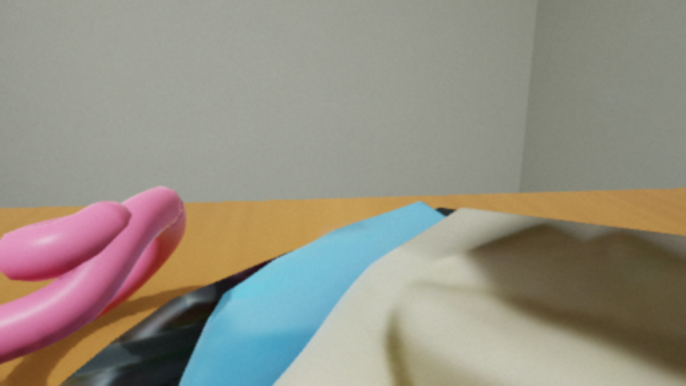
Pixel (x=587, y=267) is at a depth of 124 millimeters.
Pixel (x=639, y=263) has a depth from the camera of 123 millimeters.
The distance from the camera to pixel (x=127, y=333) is 150 millimeters.
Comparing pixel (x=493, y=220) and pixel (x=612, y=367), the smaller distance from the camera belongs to pixel (x=612, y=367).
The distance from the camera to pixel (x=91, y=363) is 136 millimeters.
